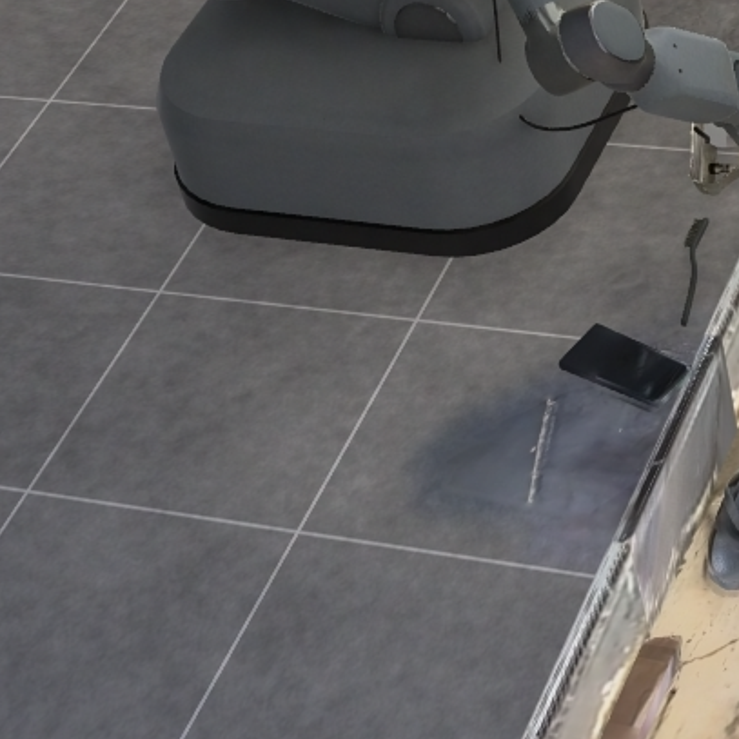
(1) how far the surface at (x=487, y=111) from the surface at (x=563, y=120)
Solution: approx 0.13 meters
(2) need distance the brown wooden beam seen at (x=660, y=670) to the black phone seen at (x=658, y=376)
Solution: ~0.39 meters
(3) Which object, the surface at (x=703, y=128) or the brown wooden beam seen at (x=660, y=670), has more distance to the camera?
Solution: That's the surface at (x=703, y=128).
(4) how far is it the surface at (x=703, y=128) to the surface at (x=670, y=660)
Solution: Straight line: 0.87 meters.
(5) Length of the straight line joining the surface at (x=592, y=344) and the surface at (x=623, y=345)?
Solution: 0.04 meters or so.
(6) Need depth of the black phone seen at (x=658, y=376) from the camera.
Solution: 3.31 meters, roughly.
